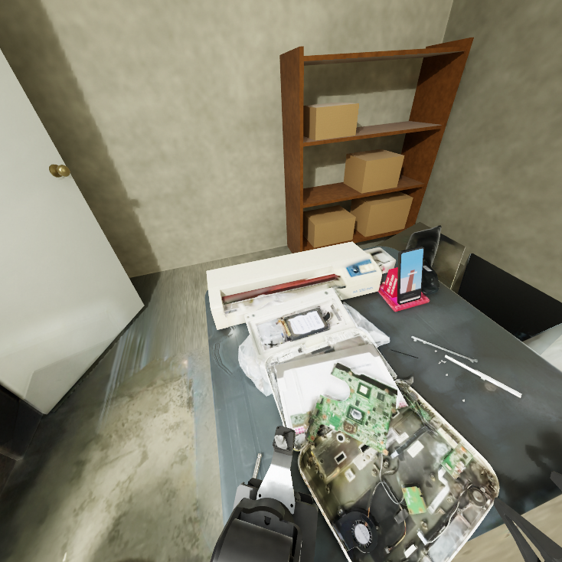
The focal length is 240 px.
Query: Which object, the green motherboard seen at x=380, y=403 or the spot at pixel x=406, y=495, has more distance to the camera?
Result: the green motherboard seen at x=380, y=403
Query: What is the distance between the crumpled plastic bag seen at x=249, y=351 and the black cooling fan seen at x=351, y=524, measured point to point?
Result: 342 mm
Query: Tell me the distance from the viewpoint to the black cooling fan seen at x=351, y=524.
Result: 367 mm
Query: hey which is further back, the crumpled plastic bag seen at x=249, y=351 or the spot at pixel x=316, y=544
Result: the crumpled plastic bag seen at x=249, y=351
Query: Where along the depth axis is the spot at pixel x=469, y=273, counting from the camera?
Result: 925 mm
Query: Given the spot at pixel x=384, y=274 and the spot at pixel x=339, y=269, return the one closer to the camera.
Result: the spot at pixel x=339, y=269
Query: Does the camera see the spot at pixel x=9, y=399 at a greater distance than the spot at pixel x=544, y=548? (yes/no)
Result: yes
